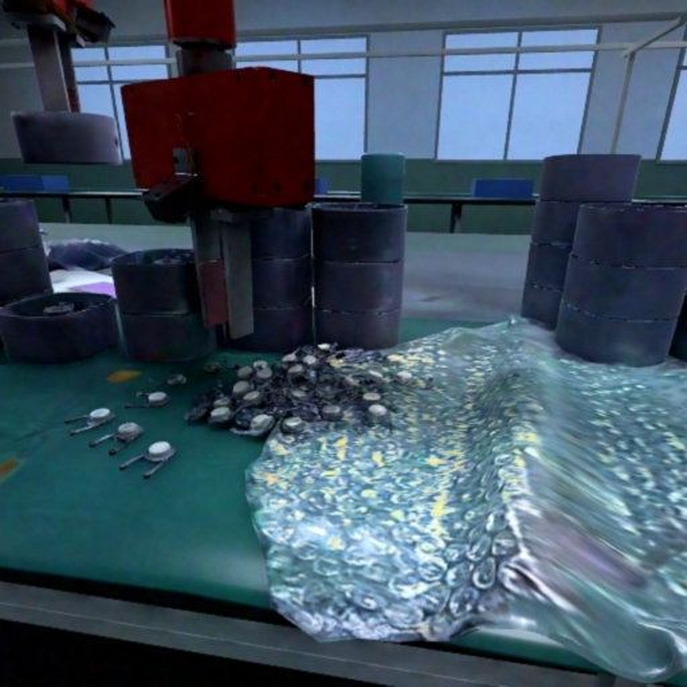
Prompt: depth of the dark grey housing near [332, 234]
(Unit: centimeters) No need to be exact. Say it as you would aloud.
Response: Thirty-seven centimetres

Prompt: So how far is the dark grey housing near [332, 234] from the surface at [497, 498] in centimeters? No need to be exact. Say it as you would aloud.
Response: Twenty-five centimetres

Prompt: I'd like the distance from the camera to the surface at [648, 239]. (Unit: centimeters) No need to be exact. Say it as you would aloud.
Response: Thirty-four centimetres

Prompt: Need depth of the surface at [550, 581] from the camera. (Unit: centimeters) No need to be exact. Say it as you would aloud.
Response: Fifteen centimetres

